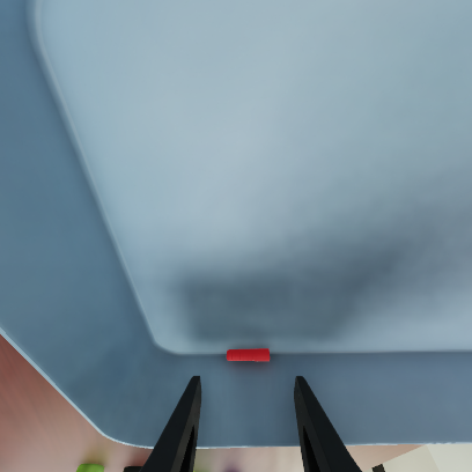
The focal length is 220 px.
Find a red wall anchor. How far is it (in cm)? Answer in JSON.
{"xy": [241, 354], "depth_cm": 12.9}
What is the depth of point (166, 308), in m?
0.112
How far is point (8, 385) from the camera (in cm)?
16.2
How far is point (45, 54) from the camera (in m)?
0.057
